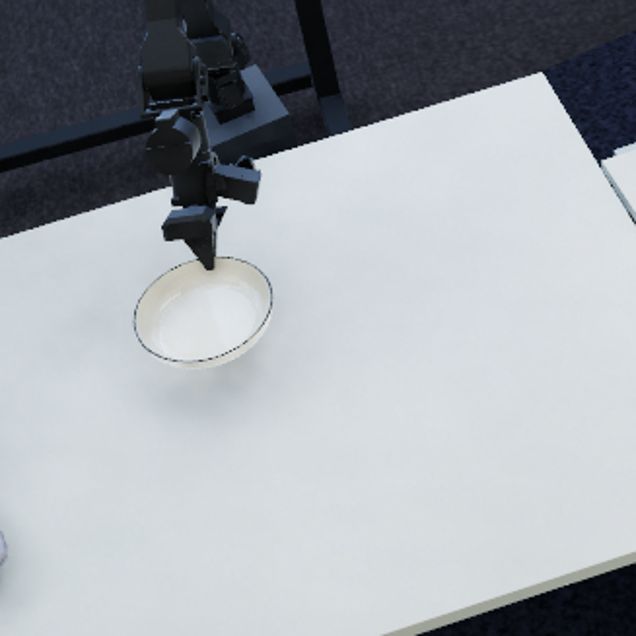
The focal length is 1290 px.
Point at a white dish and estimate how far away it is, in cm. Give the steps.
Pixel: (205, 321)
Endpoints: (142, 344), (268, 281)
Apparent size = √((268 - 142)² + (344 - 281)²) = 141 px
True size ≈ 17.7 cm
Distance = focal length · true size / apparent size = 1290 · 17.7 / 141 = 161.9 cm
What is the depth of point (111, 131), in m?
2.952
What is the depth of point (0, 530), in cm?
153.0
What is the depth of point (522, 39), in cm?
311.7
